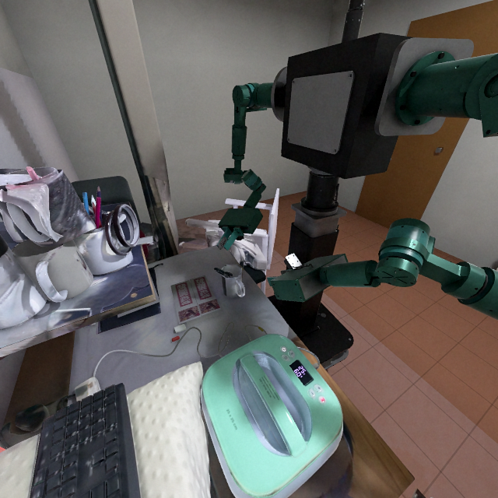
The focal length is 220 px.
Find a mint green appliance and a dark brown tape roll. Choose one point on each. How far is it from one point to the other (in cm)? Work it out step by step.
Mint green appliance: pixel (262, 446), depth ~ 40.4 cm
Dark brown tape roll: pixel (122, 240), depth ~ 42.5 cm
Offset in the image plane ~ 46.9 cm
Depth offset = 42.5 - 40.4 = 2.1 cm
Distance = sqrt(offset in the image plane**2 + depth offset**2) = sqrt(46.9**2 + 2.1**2) = 46.9 cm
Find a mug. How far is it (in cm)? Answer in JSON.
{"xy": [51, 270], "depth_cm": 35.7}
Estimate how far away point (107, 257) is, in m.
0.432
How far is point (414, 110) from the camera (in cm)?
42.5
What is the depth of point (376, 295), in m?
1.871
